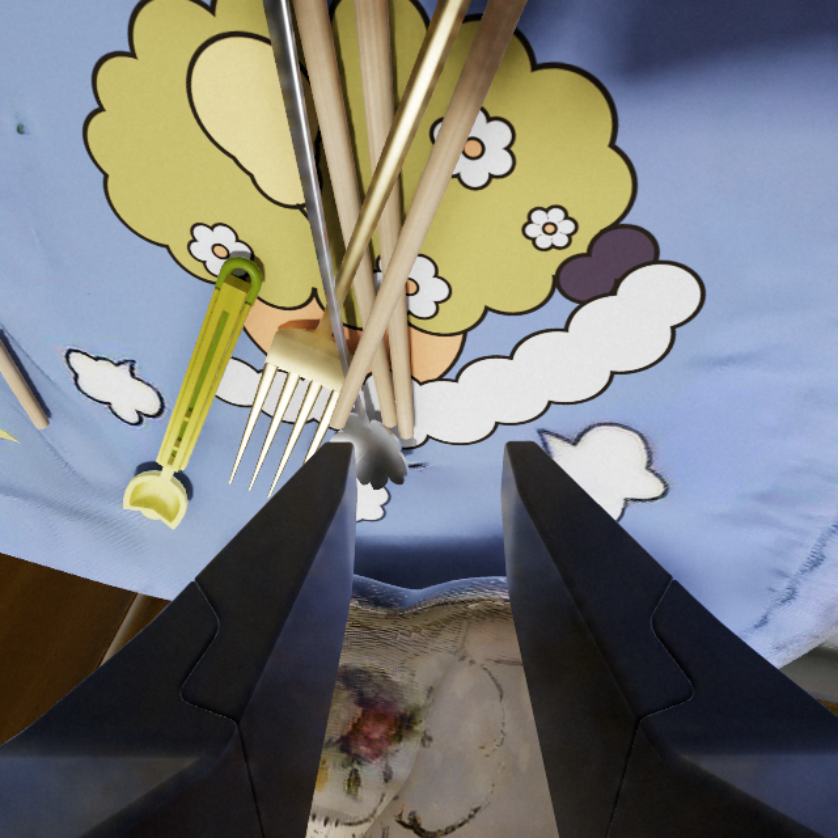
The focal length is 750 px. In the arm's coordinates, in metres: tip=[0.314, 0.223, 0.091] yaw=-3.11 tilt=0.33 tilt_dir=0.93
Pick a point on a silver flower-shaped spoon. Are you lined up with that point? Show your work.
Silver flower-shaped spoon: at (283, 60)
Where the gripper would land: (506, 168)
Error right in the image ≈ -0.044 m
Error up in the image ≈ 0.022 m
Image right, in the arm's axes = (cos(yaw), sin(yaw)) = (cos(-3.11), sin(-3.11)) = (-1.000, -0.032)
Image up, in the arm's axes = (-sin(yaw), cos(yaw)) = (0.032, -1.000)
Move = error right × image right + error up × image up = -0.044 × (-1.000, -0.032) + 0.022 × (0.032, -1.000) = (0.045, -0.021) m
Goal = tip + move = (0.314, 0.223) + (0.045, -0.021) = (0.359, 0.202) m
Distance to move = √(0.045² + (-0.021)²) = 0.050 m
Lined up (within 0.02 m)? 0.050 ≥ 0.02, so no
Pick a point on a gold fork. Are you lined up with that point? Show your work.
Gold fork: at (447, 33)
Where the gripper would land: (506, 168)
Error right in the image ≈ -0.013 m
Error up in the image ≈ 0.029 m
Image right, in the arm's axes = (cos(yaw), sin(yaw)) = (cos(-3.11), sin(-3.11)) = (-1.000, -0.032)
Image up, in the arm's axes = (-sin(yaw), cos(yaw)) = (0.032, -1.000)
Move = error right × image right + error up × image up = -0.013 × (-1.000, -0.032) + 0.029 × (0.032, -1.000) = (0.014, -0.029) m
Goal = tip + move = (0.314, 0.223) + (0.014, -0.029) = (0.328, 0.194) m
Distance to move = √(0.014² + (-0.029)²) = 0.032 m
Lined up (within 0.02 m)? 0.032 ≥ 0.02, so no
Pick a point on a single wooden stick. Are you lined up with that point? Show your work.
Single wooden stick: at (5, 364)
Where the gripper would land: (506, 168)
Error right in the image ≈ -0.156 m
Error up in the image ≈ -0.085 m
Image right, in the arm's axes = (cos(yaw), sin(yaw)) = (cos(-3.11), sin(-3.11)) = (-1.000, -0.032)
Image up, in the arm's axes = (-sin(yaw), cos(yaw)) = (0.032, -1.000)
Move = error right × image right + error up × image up = -0.156 × (-1.000, -0.032) + (-0.085) × (0.032, -1.000) = (0.153, 0.090) m
Goal = tip + move = (0.314, 0.223) + (0.153, 0.090) = (0.467, 0.313) m
Distance to move = √(0.153² + 0.090²) = 0.178 m
Lined up (within 0.02 m)? 0.178 ≥ 0.02, so no
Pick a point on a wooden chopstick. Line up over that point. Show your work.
Wooden chopstick: at (494, 42)
Where the gripper would land: (506, 168)
Error right in the image ≈ -0.004 m
Error up in the image ≈ 0.030 m
Image right, in the arm's axes = (cos(yaw), sin(yaw)) = (cos(-3.11), sin(-3.11)) = (-1.000, -0.032)
Image up, in the arm's axes = (-sin(yaw), cos(yaw)) = (0.032, -1.000)
Move = error right × image right + error up × image up = -0.004 × (-1.000, -0.032) + 0.030 × (0.032, -1.000) = (0.005, -0.030) m
Goal = tip + move = (0.314, 0.223) + (0.005, -0.030) = (0.319, 0.193) m
Distance to move = √(0.005² + (-0.030)²) = 0.030 m
Lined up already (within 0.02 m)? 0.030 ≥ 0.02, so no
